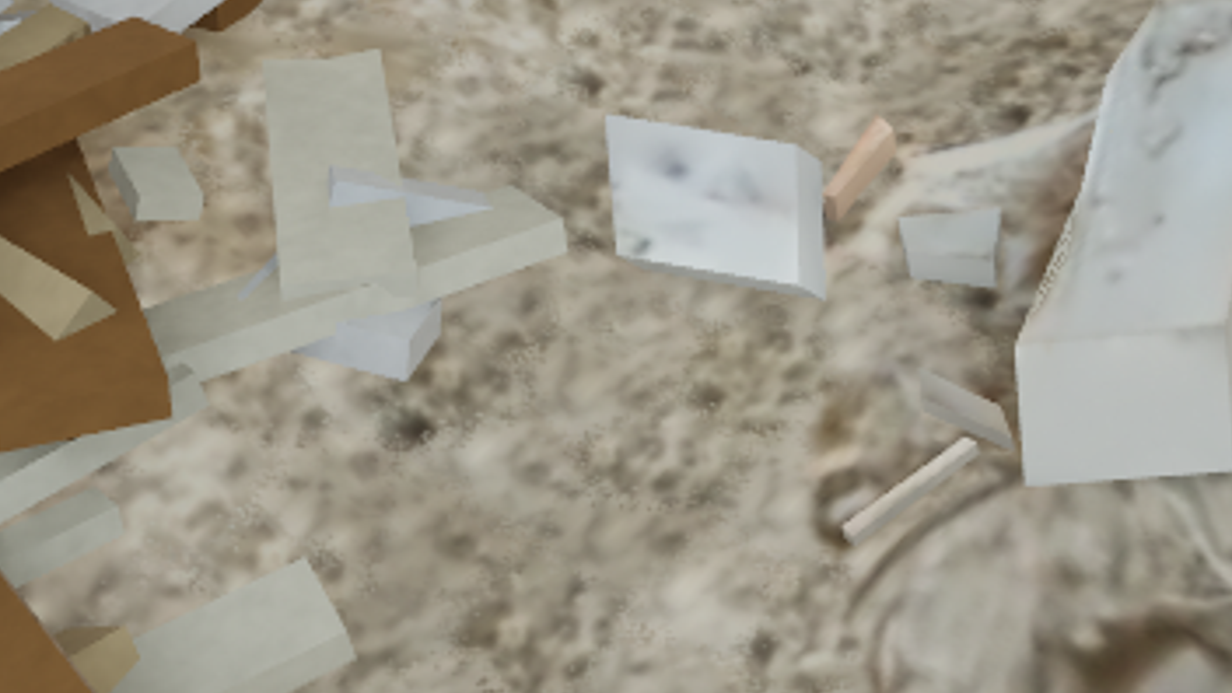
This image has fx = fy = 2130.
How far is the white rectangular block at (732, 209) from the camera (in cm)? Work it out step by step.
Real span ≈ 17.1 cm
Endpoints: (612, 189), (821, 224)
Span in pixels = √((821 − 612)² + (224 − 189)²) = 212 px
Depth = focal length × real span / span in pixels = 2130 × 17.1 / 212 = 171.8 cm
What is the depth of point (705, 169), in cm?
172.1
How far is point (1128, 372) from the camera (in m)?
1.494
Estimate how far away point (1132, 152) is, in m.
1.611
